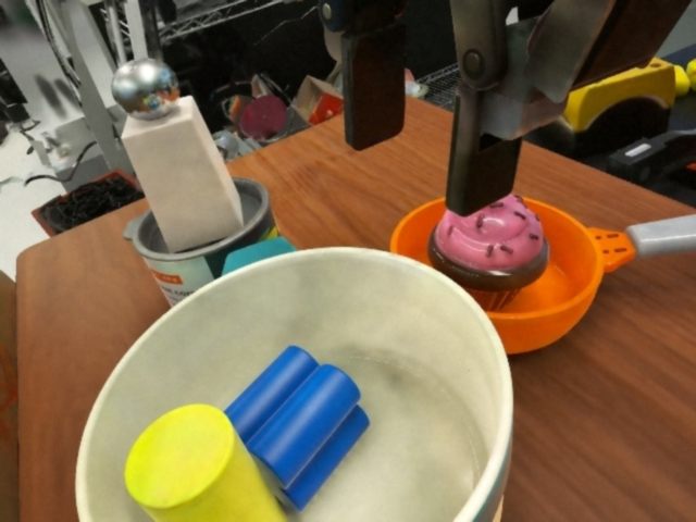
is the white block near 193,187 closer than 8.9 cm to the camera No
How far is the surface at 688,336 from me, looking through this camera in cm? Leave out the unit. 20.3
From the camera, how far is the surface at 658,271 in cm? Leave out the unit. 23.3
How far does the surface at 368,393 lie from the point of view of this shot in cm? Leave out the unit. 20.8
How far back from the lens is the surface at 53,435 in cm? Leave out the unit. 22.8
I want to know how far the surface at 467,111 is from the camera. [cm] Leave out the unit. 12.2
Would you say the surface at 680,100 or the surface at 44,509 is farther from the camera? surface at 680,100
